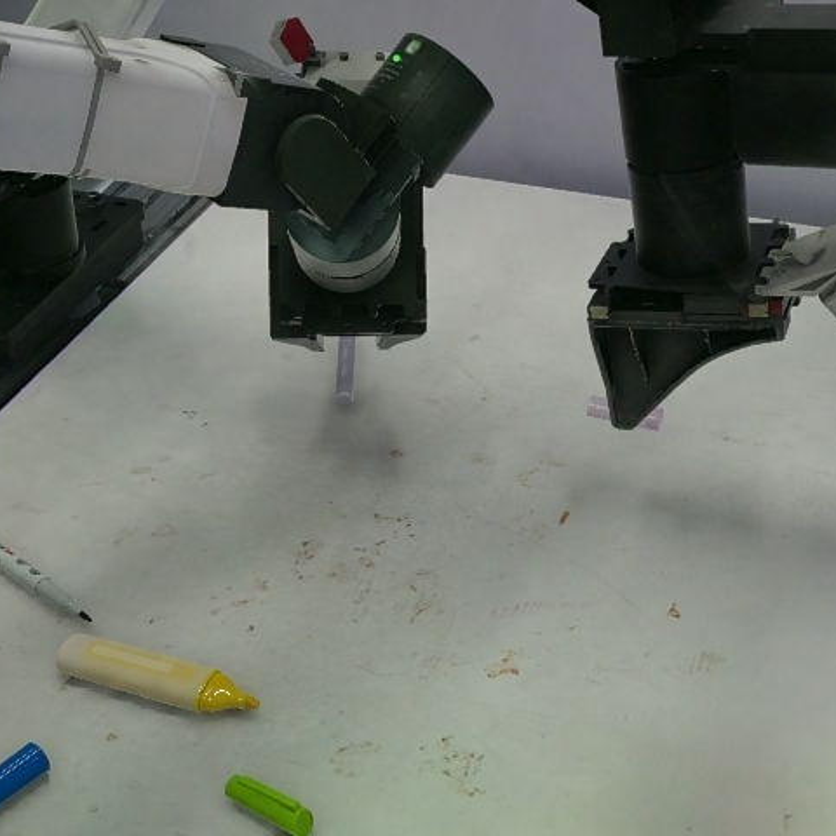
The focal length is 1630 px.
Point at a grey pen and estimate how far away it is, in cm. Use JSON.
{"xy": [342, 385], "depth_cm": 98.5}
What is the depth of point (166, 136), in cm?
68.4
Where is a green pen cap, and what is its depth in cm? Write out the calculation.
Position in the image: (262, 796)
Endpoints: (229, 780), (311, 827)
Size in pixels = √((311 - 229)² + (827 - 780)²) = 95 px
Actual size ≈ 4.3 cm
Depth = focal length · actual size / size in pixels = 1630 · 4.3 / 95 = 73.8 cm
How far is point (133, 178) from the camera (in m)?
0.69
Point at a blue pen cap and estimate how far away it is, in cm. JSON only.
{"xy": [4, 774], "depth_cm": 71.5}
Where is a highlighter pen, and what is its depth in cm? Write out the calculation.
Position in the image: (220, 694)
Endpoints: (57, 649), (259, 704)
Size in pixels = √((259 - 57)² + (704 - 649)²) = 209 px
Actual size ≈ 10.4 cm
Depth = focal length · actual size / size in pixels = 1630 · 10.4 / 209 = 81.1 cm
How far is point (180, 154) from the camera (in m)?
0.69
